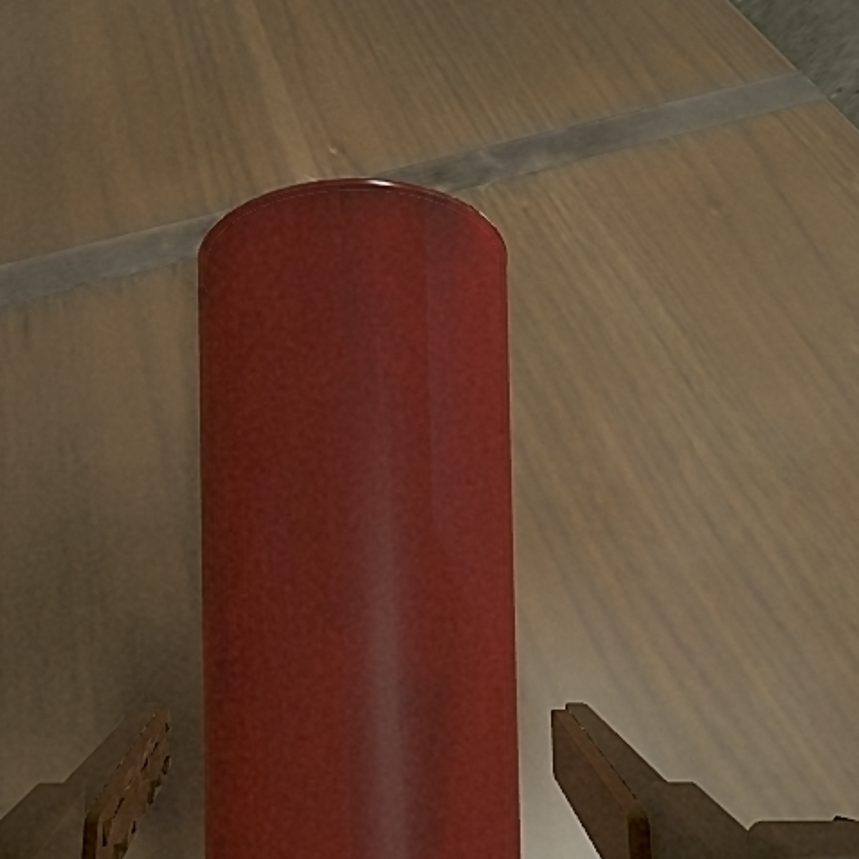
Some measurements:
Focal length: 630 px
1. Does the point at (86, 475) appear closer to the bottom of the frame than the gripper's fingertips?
no
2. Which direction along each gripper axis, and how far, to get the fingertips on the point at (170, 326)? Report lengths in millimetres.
63 millimetres to the left, 93 millimetres up and 76 millimetres forward
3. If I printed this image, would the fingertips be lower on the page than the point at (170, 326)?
yes
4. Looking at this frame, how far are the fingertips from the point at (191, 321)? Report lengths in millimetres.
around 134 millimetres
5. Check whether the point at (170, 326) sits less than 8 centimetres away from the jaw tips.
no
